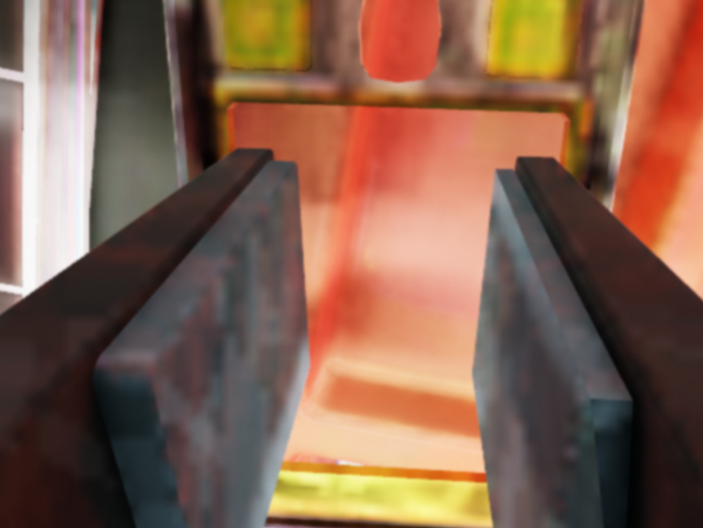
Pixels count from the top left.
Looking through the camera, pixel [183, 208] is about 1.8 inches away.
From the lens, pixel [317, 475] is about 3.0 inches away.
In camera coordinates, pixel [478, 451] has a depth of 4.7 inches.
